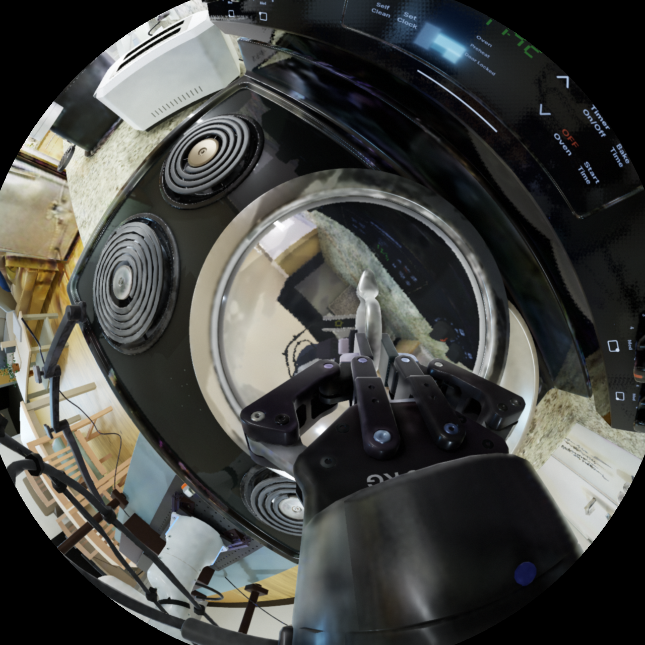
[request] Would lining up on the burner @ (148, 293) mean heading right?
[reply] no
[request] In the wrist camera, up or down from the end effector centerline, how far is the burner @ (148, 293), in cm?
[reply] up 1.7
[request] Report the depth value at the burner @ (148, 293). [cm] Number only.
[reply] 27.6
